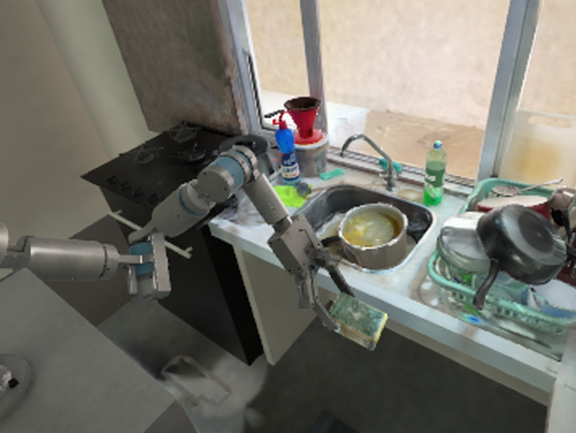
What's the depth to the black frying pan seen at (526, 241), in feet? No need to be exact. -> 3 feet
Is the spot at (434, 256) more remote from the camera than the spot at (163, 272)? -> yes
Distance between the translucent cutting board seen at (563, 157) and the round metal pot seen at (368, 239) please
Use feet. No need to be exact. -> 2 feet
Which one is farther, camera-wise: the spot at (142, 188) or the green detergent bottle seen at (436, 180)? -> the spot at (142, 188)
